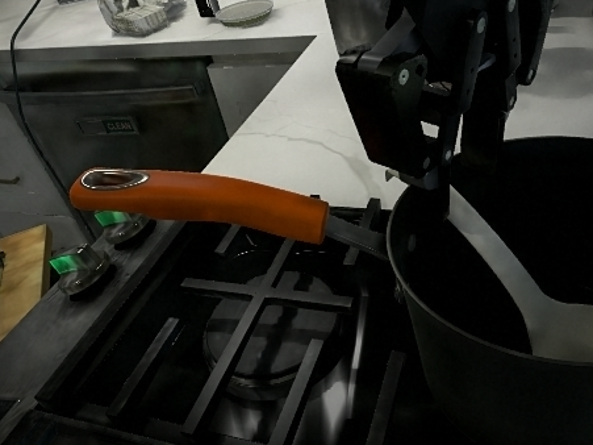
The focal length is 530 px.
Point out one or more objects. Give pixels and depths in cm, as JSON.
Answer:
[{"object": "range knob", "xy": [76, 263], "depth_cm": 51.6}, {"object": "black stove grate", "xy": [61, 381], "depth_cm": 40.0}]

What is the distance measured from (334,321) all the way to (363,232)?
0.155m

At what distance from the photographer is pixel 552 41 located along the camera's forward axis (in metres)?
0.756

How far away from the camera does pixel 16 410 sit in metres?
0.420

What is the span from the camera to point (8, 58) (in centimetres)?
128.9

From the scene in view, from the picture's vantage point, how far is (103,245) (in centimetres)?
60.8

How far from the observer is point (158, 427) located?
1.230 ft

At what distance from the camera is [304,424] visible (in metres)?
0.387

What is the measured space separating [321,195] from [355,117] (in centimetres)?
35.0

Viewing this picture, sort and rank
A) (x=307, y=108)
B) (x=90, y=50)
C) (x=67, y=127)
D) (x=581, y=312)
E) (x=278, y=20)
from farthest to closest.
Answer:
(x=67, y=127) > (x=90, y=50) > (x=278, y=20) > (x=307, y=108) > (x=581, y=312)

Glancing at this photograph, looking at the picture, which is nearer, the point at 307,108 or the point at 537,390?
the point at 537,390

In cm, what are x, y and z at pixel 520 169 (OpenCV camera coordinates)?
(14.2, -3.4, 32.8)

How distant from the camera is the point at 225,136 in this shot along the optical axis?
4.050ft

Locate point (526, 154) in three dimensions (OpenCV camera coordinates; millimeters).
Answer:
(144, -42, 323)

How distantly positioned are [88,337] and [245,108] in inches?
31.50

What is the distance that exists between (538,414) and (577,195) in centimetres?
15.5

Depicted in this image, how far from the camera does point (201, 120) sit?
123.0 centimetres

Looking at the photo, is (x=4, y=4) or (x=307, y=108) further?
(x=4, y=4)
